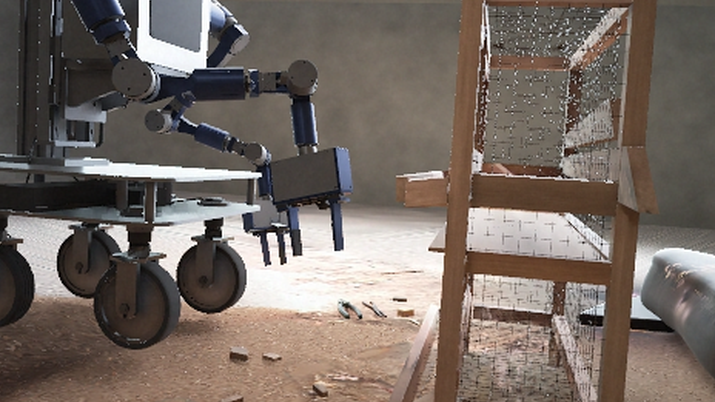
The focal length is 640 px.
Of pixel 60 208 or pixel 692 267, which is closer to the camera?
pixel 60 208

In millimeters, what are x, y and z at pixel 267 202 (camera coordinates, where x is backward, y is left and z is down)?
(-1821, 256, 4)

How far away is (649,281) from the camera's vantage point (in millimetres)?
1873

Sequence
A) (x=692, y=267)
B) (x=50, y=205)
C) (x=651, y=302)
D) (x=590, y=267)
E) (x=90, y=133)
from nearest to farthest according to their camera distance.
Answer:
(x=590, y=267)
(x=50, y=205)
(x=90, y=133)
(x=692, y=267)
(x=651, y=302)

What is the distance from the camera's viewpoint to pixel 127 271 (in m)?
1.248

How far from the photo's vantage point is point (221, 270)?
1564mm

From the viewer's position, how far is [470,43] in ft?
2.507

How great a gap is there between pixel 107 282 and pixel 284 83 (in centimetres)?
53.8

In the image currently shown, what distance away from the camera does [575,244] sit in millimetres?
921

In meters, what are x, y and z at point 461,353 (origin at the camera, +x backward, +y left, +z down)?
(-0.976, -0.159, 0.233)

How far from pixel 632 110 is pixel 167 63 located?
3.260 feet

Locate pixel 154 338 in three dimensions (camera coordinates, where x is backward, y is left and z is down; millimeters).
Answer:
(-1260, 397, 269)

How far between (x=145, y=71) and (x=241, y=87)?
0.170 metres

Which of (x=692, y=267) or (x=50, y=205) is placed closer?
(x=50, y=205)

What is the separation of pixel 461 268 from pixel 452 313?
5.6 cm

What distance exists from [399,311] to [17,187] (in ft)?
3.202

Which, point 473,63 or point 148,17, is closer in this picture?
point 473,63

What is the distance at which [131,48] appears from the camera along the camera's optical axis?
3.501ft

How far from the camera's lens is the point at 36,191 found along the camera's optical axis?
123.6 cm

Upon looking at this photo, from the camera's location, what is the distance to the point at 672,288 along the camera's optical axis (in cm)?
167.8

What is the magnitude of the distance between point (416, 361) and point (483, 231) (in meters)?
0.240

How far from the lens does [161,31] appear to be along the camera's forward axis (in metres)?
1.342

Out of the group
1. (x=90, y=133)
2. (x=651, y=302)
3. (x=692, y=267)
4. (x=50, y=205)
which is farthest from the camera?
(x=651, y=302)
